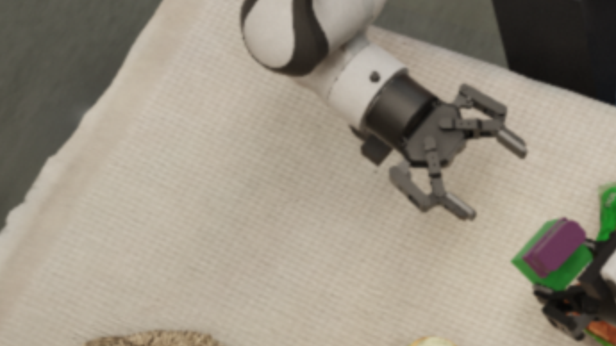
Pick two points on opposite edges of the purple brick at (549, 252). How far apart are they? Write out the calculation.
Real size ≈ 7.1 cm
Edges: (532, 270), (578, 224)
Apparent size = √((578 - 532)² + (270 - 224)²) = 65 px
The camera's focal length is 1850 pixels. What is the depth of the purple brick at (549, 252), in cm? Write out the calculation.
Distance = focal length · real size / apparent size = 1850 · 7.1 / 65 = 202.1 cm
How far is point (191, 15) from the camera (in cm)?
242.4
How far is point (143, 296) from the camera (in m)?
2.23
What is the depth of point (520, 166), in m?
2.24
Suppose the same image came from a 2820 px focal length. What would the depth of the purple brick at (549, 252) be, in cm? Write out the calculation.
Distance = focal length · real size / apparent size = 2820 · 7.1 / 65 = 308.0 cm
